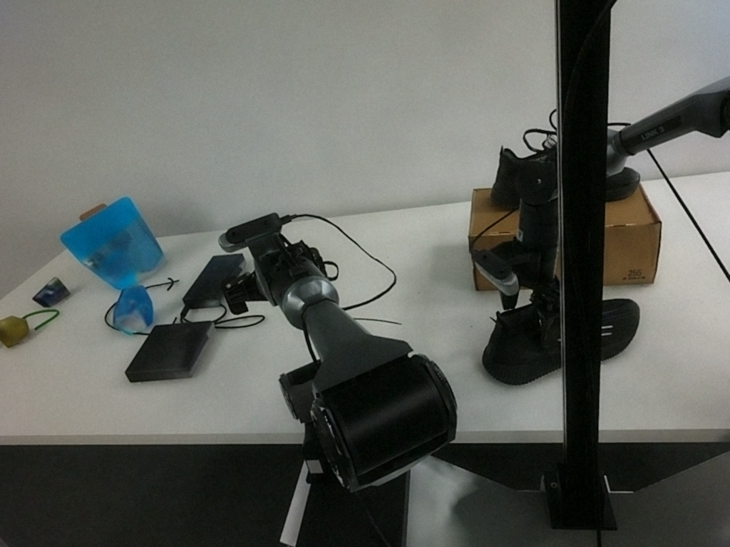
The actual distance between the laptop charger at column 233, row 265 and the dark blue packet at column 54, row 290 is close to 19.5 inches.
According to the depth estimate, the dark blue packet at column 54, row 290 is 52.3 inches from the camera.
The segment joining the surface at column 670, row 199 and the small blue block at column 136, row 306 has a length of 48.0 inches.
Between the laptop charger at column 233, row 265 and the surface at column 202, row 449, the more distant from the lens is the surface at column 202, row 449.
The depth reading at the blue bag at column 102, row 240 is 49.7 inches.
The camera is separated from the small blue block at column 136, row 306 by 44.1 inches.
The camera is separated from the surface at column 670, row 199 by 45.9 inches.
